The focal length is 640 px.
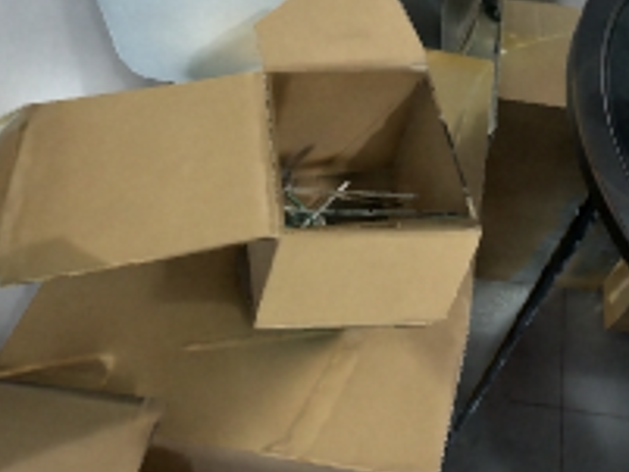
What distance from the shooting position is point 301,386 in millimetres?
417

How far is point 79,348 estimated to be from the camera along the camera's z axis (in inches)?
17.28

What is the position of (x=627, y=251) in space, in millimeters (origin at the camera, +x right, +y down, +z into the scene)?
(169, 8, 313)

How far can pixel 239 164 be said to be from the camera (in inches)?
13.89

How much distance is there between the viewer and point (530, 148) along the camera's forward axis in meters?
0.80

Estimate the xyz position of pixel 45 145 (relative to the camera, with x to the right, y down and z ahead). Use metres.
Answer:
(-0.130, -0.053, 0.376)

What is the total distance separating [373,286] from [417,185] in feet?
0.41

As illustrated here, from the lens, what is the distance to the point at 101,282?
45.8cm

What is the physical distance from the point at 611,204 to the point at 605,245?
29.44 inches

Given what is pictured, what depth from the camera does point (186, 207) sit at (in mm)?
345

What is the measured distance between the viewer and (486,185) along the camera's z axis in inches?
35.42

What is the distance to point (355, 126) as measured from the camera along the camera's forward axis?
43.2cm

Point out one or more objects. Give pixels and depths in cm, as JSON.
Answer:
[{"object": "small open cardboard box", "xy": [333, 67], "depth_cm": 38.3}]
